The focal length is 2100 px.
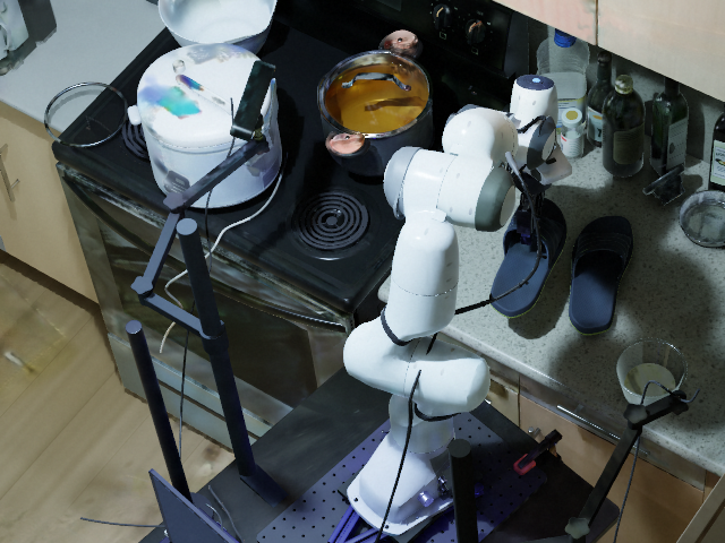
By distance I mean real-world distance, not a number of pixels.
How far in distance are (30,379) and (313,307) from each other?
124.3cm

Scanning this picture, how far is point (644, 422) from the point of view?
334.6cm

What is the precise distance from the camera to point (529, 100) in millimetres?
3761

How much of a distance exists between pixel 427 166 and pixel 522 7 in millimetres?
468

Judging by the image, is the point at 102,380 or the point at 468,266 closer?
the point at 468,266

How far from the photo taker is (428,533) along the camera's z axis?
12.391 ft

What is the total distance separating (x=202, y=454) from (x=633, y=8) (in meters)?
1.86

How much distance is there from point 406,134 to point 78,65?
2.728ft

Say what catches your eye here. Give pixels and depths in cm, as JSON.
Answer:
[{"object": "dark green bottle", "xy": [667, 148], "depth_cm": 413.8}, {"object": "glass lid", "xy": [87, 103], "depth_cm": 435.8}, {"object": "olive oil bottle", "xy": [614, 151], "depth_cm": 415.9}]

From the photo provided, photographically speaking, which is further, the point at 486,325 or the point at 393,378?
the point at 486,325

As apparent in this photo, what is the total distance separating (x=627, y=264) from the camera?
13.392 feet

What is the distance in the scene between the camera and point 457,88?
4333mm

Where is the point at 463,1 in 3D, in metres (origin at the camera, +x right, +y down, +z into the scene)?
(0.199, -0.531, 4.128)

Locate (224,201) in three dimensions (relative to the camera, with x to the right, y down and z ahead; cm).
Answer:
(-27.2, -13.8, 415.1)

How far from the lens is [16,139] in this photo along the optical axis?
468.3 cm

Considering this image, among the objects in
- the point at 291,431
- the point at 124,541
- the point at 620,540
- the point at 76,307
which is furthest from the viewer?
the point at 76,307

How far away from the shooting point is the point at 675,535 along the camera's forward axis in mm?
4153

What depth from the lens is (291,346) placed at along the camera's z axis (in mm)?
4309
